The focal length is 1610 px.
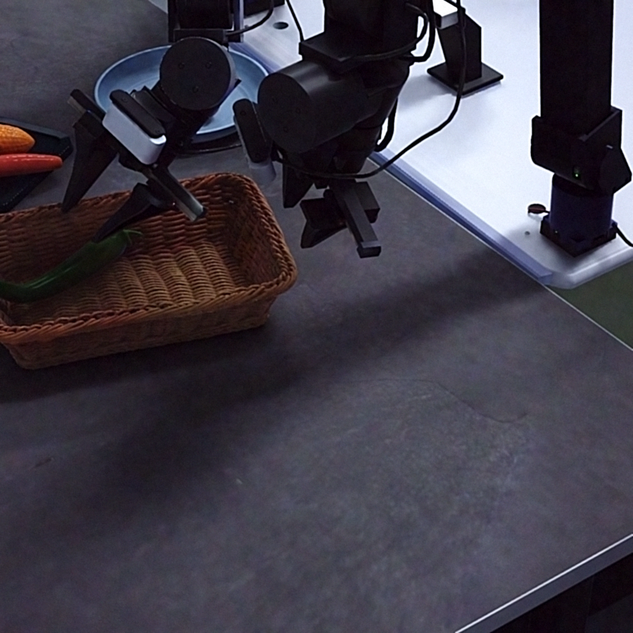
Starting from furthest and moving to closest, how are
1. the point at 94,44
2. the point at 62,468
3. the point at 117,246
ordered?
the point at 94,44
the point at 117,246
the point at 62,468

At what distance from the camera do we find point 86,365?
1.451 metres

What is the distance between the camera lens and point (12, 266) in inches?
60.43

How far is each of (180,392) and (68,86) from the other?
55.8 cm

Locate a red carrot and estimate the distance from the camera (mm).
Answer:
[12,162], 1658 mm

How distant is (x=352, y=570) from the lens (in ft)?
4.116

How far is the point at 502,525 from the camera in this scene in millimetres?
1293

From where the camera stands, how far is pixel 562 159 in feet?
4.883

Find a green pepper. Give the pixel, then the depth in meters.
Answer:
(50, 287), 1.490 meters

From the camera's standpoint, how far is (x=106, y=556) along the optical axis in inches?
49.88

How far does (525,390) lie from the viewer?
1422 mm

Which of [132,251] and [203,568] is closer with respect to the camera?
[203,568]

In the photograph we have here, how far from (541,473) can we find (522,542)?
0.271 ft

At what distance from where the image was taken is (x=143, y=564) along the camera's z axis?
1.260 m

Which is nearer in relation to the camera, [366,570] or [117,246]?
[366,570]

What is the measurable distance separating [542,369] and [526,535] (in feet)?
0.684

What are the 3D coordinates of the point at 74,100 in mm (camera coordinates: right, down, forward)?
(-224, -200, 1487)

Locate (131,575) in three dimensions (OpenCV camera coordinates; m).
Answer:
(-0.143, 0.202, 1.251)

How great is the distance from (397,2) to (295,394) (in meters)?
0.400
